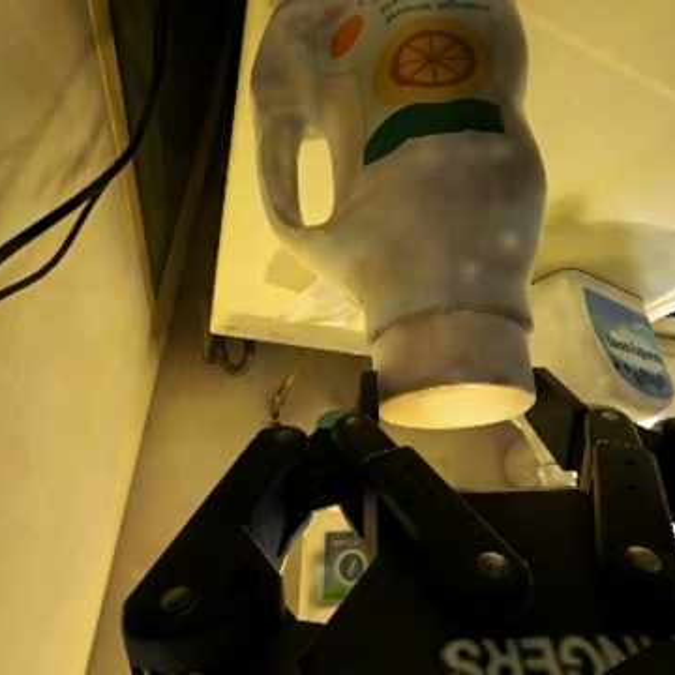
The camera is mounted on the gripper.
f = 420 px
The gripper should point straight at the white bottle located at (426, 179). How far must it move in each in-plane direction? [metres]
left 0.010, up 0.078
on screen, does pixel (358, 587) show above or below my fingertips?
below
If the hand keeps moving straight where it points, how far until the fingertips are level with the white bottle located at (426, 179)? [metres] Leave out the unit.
0.017
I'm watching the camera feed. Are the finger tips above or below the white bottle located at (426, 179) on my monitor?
below
